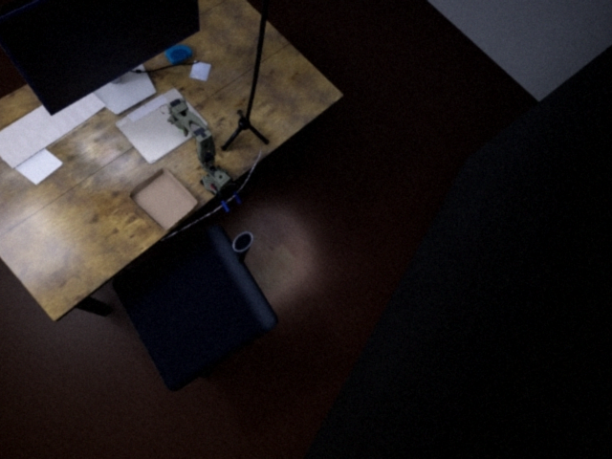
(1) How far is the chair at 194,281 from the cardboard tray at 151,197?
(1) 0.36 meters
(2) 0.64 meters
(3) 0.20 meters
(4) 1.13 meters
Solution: 1
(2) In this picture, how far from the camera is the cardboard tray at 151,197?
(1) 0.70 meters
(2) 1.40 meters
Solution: 2
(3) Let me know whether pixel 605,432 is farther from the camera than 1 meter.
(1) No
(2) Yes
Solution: 1
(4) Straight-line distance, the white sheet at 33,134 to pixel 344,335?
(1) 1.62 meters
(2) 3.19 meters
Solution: 1
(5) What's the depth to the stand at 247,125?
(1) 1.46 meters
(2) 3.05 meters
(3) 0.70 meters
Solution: 1
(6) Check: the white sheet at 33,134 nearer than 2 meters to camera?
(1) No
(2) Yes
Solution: 2
